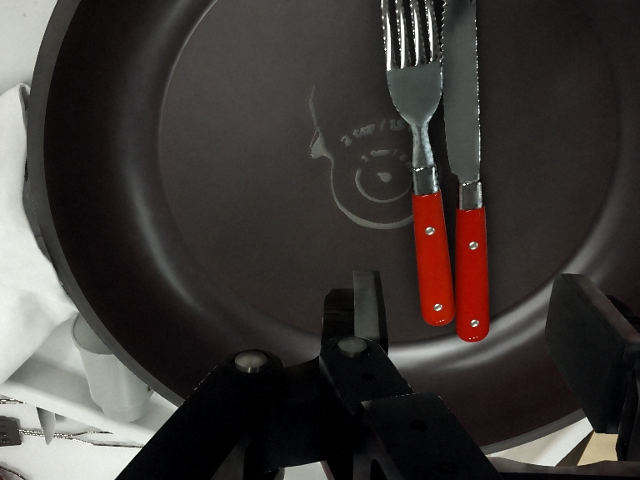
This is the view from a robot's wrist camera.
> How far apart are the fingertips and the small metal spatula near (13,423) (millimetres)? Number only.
385
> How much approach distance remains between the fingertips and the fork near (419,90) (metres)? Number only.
0.141
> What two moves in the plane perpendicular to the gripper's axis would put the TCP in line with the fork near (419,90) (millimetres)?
right by 4; up by 35
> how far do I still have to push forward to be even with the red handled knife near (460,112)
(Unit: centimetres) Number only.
15.4
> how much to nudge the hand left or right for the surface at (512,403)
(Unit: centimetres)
right by 6.6
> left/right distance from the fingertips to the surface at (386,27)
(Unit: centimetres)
left by 1.1
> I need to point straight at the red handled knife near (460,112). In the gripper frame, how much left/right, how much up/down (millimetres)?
right by 26; up by 23
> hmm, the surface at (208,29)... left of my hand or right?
left
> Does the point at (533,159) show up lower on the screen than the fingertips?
no
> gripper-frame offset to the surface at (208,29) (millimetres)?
left by 90; up by 60; forward by 154
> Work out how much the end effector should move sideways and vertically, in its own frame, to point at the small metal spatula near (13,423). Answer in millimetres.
left by 251; down by 200
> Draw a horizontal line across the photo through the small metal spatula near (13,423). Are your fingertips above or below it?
above
